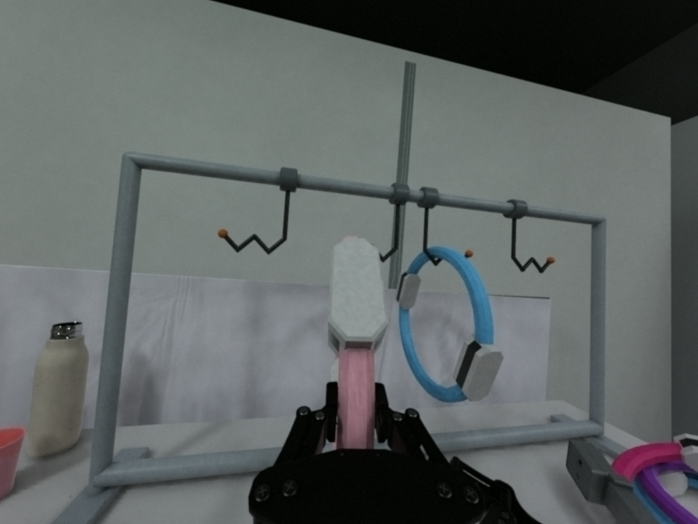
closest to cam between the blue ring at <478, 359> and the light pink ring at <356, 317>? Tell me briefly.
The light pink ring, it seems.
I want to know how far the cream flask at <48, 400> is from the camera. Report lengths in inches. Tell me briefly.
About 16.3 inches from the camera.
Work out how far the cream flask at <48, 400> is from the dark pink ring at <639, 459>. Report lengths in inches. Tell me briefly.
Around 38.7 inches.
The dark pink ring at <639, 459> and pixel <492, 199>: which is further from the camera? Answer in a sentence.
The more distant is pixel <492, 199>.
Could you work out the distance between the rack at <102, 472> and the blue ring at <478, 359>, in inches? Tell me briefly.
Close to 21.7 inches.
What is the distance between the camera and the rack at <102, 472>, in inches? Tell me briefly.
Somewhere near 13.7 inches.
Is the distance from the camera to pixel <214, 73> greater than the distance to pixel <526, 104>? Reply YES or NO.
NO
